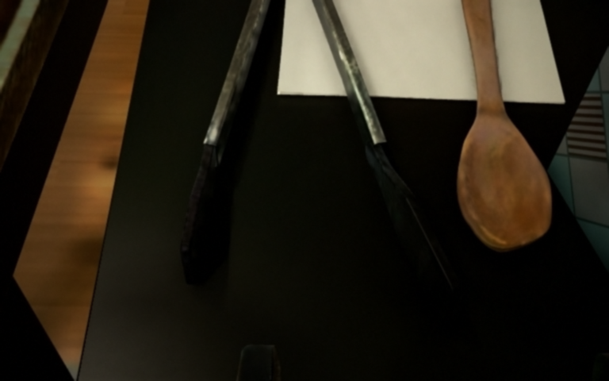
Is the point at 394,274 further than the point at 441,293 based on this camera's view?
Yes

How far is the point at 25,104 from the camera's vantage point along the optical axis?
14.69 inches

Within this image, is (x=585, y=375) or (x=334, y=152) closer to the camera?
(x=585, y=375)

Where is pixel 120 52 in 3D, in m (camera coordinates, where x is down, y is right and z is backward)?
(-0.277, -0.371, -1.451)

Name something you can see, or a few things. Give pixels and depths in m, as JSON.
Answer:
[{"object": "wooden spoon", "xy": [503, 170], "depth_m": 0.384}]

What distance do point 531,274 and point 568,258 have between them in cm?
2.2

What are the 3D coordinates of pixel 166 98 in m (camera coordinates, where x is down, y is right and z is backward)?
(-0.053, -0.080, -0.416)

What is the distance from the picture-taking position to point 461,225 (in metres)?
0.368

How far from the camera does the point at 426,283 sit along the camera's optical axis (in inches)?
13.22

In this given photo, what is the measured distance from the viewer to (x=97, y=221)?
1.204 meters

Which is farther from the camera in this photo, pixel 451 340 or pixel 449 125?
pixel 449 125

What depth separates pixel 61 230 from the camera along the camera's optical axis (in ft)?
3.911

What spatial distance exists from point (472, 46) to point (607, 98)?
0.124 m

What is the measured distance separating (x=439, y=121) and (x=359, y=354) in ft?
0.499

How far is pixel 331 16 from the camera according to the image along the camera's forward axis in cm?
42.7

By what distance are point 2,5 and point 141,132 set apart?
97mm

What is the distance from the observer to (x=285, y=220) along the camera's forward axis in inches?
14.46

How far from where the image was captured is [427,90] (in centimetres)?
42.2
